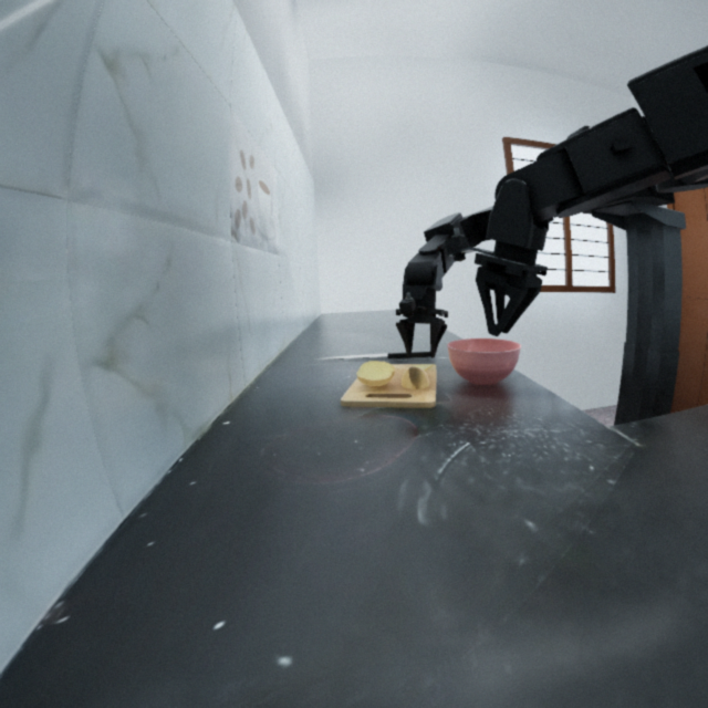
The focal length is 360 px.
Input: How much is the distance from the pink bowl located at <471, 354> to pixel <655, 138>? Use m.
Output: 0.465
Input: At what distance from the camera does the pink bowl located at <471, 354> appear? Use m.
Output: 0.621
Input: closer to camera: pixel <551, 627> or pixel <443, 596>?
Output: pixel <551, 627>
